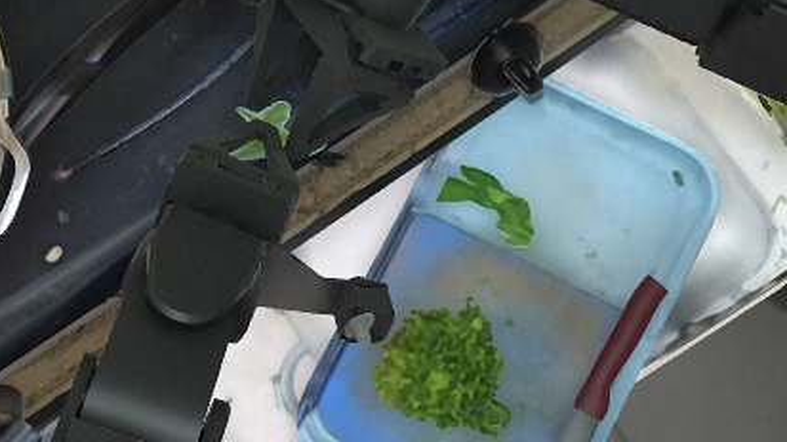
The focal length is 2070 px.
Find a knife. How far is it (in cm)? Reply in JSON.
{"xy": [648, 290], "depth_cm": 136.4}
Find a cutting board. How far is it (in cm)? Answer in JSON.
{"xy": [549, 336], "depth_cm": 137.2}
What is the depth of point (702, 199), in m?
1.40
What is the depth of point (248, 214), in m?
1.11
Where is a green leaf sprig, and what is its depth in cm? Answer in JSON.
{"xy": [483, 183], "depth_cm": 142.0}
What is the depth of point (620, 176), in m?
1.42
